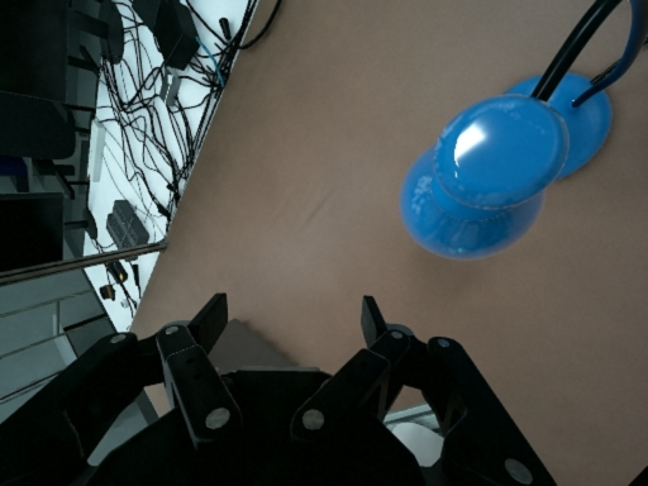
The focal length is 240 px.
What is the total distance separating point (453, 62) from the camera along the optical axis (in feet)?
1.28

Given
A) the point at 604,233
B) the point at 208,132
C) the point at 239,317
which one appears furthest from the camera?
the point at 239,317

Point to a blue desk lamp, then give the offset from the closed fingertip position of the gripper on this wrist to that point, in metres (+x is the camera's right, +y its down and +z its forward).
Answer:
(477, 204), offset (0.091, -0.056, -0.053)

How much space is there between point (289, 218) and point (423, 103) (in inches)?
15.17

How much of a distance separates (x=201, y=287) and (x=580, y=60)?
111.2 centimetres

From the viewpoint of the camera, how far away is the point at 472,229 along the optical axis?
0.564 feet

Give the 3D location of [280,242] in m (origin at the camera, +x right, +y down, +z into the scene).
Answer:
(-0.121, -0.002, 0.677)

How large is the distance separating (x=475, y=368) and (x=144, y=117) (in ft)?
3.98

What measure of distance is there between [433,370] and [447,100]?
0.45 meters

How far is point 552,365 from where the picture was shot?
40.6 centimetres

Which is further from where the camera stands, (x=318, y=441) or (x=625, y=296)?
(x=625, y=296)

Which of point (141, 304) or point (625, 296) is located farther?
point (141, 304)

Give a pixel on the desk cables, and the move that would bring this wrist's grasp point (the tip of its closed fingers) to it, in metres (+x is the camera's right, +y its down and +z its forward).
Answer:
[165, 210], offset (-0.611, -0.166, 0.800)

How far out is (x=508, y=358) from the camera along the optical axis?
439mm

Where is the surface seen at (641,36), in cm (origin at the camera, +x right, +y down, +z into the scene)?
(22.6, -14.7, 17.4)

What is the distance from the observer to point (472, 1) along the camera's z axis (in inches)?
14.23

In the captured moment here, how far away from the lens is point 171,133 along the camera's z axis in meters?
0.86

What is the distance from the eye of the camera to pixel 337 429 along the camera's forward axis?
65 millimetres

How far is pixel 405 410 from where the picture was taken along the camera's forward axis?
566mm
